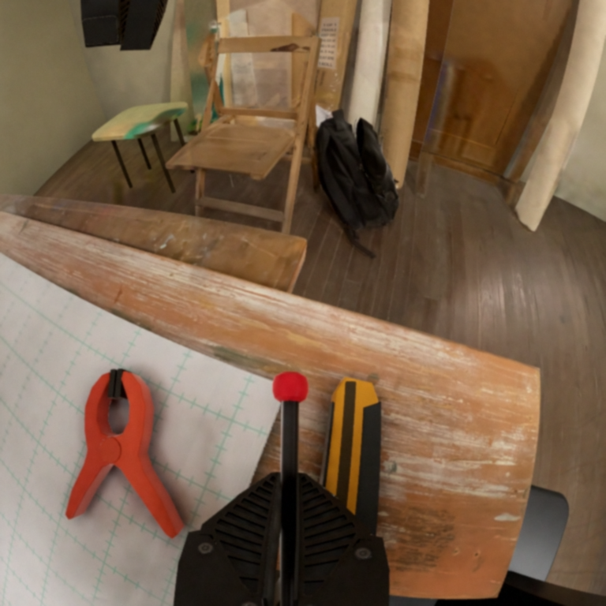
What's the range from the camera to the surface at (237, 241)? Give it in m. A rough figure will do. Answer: 0.27 metres.
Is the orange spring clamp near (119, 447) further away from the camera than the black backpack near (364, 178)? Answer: No.
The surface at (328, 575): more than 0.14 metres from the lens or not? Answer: No.
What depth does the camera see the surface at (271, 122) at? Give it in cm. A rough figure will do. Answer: 104 centimetres.
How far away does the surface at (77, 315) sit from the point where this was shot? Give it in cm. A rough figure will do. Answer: 22 centimetres.
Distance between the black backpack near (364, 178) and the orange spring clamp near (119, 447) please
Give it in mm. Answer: 1186 millimetres.
